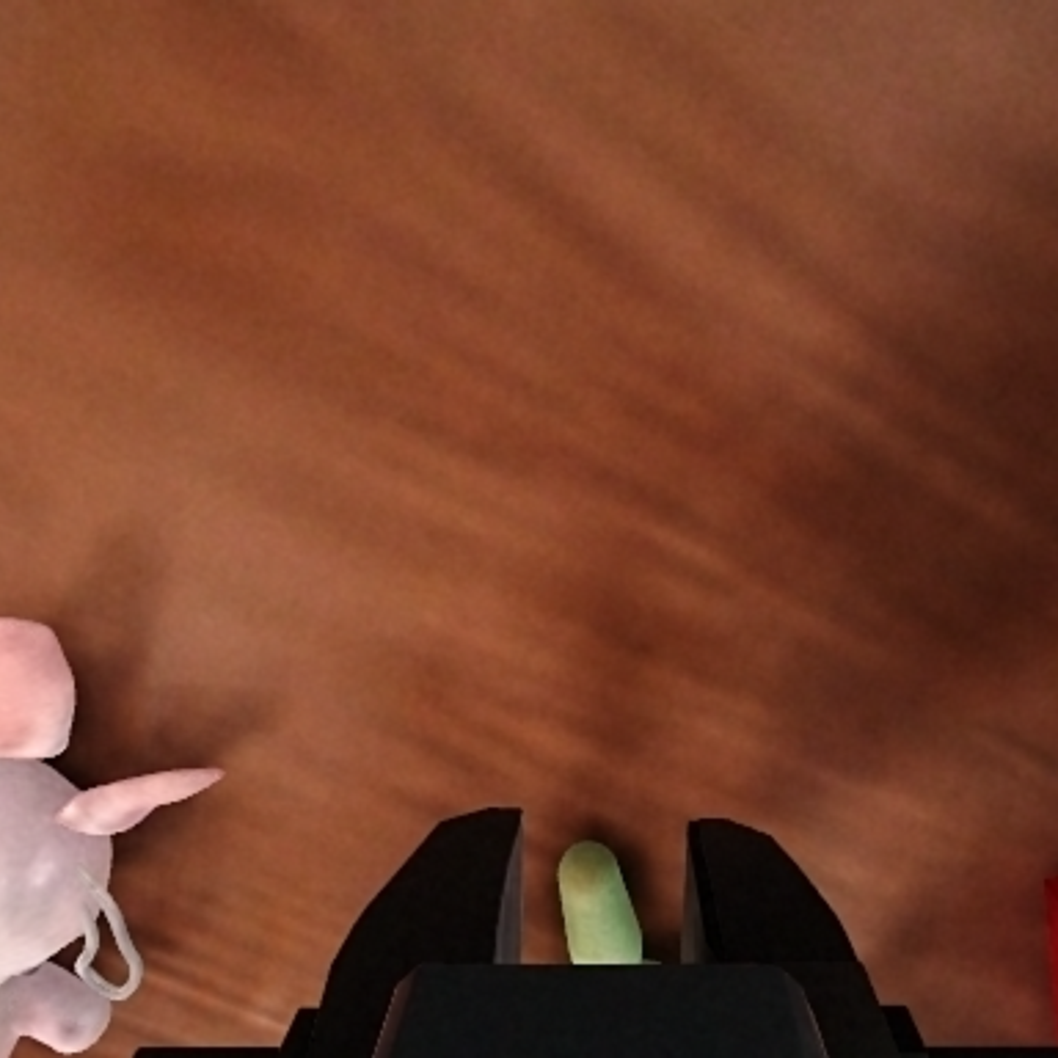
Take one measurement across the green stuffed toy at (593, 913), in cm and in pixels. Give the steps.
True size ≈ 1.2 cm
Endpoints: (565, 926), (630, 898)
Apparent size = sqrt((630 - 565)^2 + (926 - 898)^2) = 71 px
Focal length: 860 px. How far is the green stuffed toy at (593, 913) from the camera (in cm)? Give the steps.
Depth = focal length * true size / apparent size = 860 * 1.2 / 71 = 14.5 cm
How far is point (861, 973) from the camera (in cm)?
8.9
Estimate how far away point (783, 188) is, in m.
0.12
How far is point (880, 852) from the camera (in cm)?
15.3
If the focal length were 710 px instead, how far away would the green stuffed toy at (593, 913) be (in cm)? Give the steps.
Depth = focal length * true size / apparent size = 710 * 1.2 / 71 = 12.0 cm
